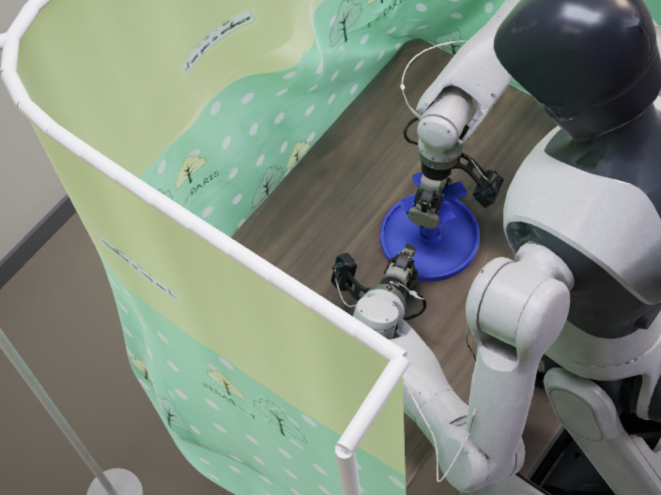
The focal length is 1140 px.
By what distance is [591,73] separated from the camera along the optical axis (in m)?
1.458

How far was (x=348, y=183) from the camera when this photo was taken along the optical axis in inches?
94.32

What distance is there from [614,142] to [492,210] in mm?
786

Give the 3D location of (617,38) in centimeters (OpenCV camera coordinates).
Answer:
(36.1, -26.3, 143.0)

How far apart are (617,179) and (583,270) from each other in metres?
0.142

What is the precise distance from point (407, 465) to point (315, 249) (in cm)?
49.4

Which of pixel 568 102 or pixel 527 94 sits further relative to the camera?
pixel 527 94

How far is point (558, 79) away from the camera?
149.1 cm

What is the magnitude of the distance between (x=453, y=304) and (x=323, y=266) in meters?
0.272

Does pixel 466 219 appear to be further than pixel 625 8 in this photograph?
Yes

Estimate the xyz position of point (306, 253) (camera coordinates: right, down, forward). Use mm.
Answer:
(-49, 12, 2316)

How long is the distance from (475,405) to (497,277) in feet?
0.706

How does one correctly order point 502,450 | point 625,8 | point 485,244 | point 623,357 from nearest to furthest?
1. point 625,8
2. point 502,450
3. point 623,357
4. point 485,244

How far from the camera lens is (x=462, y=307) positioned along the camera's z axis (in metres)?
2.231

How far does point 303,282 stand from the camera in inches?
89.85

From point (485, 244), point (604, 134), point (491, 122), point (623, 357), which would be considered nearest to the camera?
point (604, 134)

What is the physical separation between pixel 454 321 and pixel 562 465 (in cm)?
57.5

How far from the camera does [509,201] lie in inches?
67.96

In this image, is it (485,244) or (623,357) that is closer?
(623,357)

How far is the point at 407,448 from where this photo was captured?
2092mm

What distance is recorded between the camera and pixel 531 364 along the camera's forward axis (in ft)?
5.413

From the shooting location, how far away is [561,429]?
2.630m

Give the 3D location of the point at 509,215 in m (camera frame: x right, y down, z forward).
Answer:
(0.269, -0.049, 1.709)
